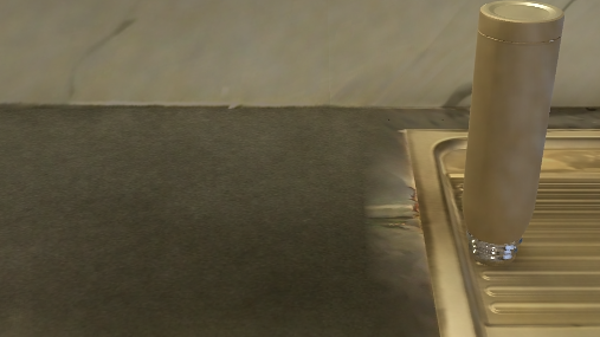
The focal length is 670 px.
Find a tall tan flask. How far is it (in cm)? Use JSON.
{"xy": [507, 69], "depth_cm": 52.2}
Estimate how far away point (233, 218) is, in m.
0.68
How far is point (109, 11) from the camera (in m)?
0.85
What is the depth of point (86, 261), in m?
0.62
